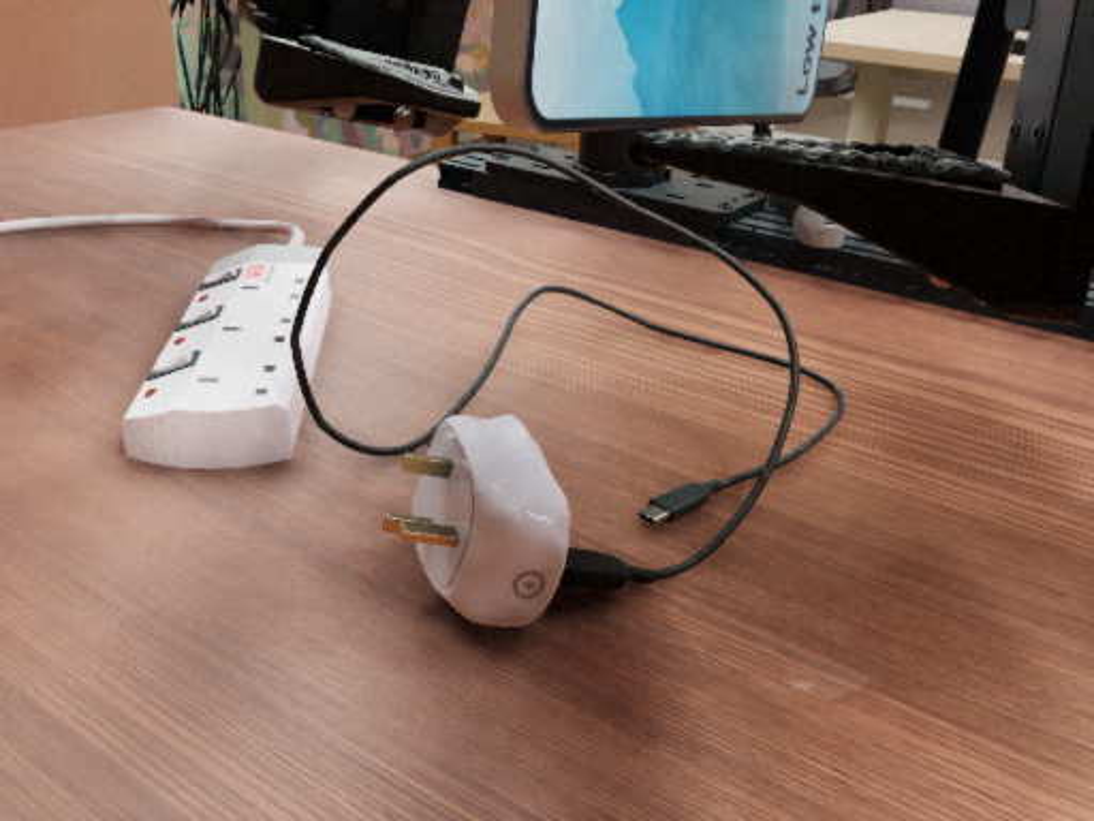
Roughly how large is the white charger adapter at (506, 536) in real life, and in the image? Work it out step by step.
Actual size ≈ 5.9 cm
Opposite edges: (429, 452), (555, 589)
Size in pixels = √((555 − 429)² + (589 − 452)²) = 186 px
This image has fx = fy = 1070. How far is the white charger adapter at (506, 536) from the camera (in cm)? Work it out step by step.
Depth = focal length × actual size ÷ size in pixels = 1070 × 5.9 ÷ 186 = 33.9 cm
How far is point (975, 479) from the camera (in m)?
0.440
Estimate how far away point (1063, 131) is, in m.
0.187
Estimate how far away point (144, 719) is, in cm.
29.4
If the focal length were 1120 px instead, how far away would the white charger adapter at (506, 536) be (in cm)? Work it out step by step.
Depth = focal length × actual size ÷ size in pixels = 1120 × 5.9 ÷ 186 = 35.5 cm
